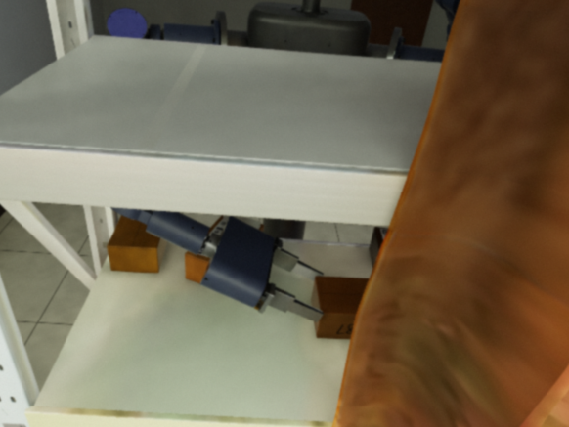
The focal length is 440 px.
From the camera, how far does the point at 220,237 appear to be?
0.66 m

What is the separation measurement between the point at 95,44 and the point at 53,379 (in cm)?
46.8

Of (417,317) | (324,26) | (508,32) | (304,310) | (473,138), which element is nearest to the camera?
(508,32)

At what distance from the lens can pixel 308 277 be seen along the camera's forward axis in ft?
2.40

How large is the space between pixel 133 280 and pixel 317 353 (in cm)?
33.4

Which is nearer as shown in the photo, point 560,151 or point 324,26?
point 560,151

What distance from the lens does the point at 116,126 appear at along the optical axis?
39.1cm

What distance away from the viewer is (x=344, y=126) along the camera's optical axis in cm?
44.1

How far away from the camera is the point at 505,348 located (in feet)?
1.19

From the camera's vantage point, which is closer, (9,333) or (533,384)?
(533,384)

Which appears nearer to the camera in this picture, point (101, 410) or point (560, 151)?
point (560, 151)

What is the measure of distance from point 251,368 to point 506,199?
41.8cm

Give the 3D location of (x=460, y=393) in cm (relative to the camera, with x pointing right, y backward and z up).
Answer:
(16.2, -41.3, -16.6)

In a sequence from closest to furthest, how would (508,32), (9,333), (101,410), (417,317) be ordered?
(508,32), (417,317), (9,333), (101,410)

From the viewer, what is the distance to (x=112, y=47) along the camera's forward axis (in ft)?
2.03

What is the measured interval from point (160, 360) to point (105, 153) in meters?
0.37

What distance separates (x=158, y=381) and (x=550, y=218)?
1.641 feet

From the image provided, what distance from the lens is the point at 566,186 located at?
0.32m

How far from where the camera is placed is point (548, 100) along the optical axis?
0.32 m

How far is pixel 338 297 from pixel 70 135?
45.6cm

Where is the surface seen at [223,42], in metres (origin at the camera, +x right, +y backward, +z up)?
(-0.147, -1.055, 0.408)

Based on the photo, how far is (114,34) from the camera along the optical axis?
1.00 metres

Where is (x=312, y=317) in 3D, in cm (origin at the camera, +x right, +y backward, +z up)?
(4.0, -64.5, -15.1)
